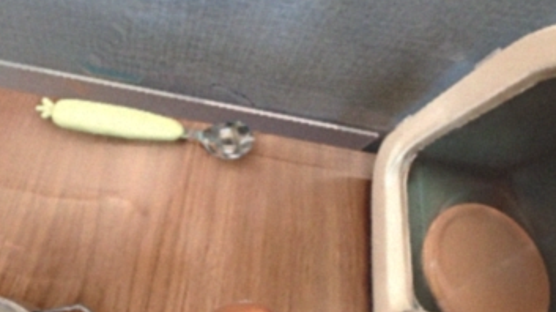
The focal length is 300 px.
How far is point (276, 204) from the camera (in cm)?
22.2
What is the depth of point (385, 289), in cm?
19.7
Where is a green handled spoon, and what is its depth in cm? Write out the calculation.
Location: (77, 114)
Endpoints: (41, 113), (253, 143)
Apparent size = sqrt((253 - 41)^2 + (143 - 113)^2) = 214 px
Real size: about 14.5 cm
Depth = focal length * real size / apparent size = 300 * 14.5 / 214 = 20.3 cm
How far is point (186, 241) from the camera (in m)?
0.204
